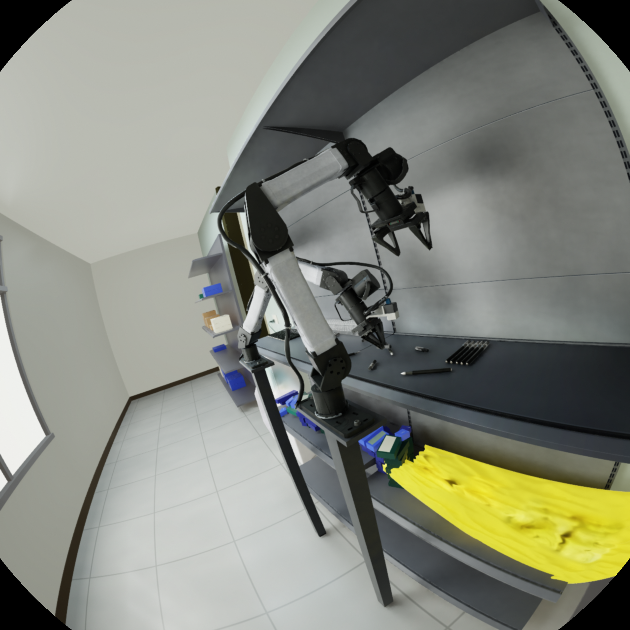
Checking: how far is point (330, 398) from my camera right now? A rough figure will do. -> About 0.51 m
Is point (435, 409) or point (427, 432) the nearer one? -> Point (435, 409)
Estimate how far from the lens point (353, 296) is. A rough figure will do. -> About 0.81 m
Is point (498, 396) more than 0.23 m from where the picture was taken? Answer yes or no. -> Yes
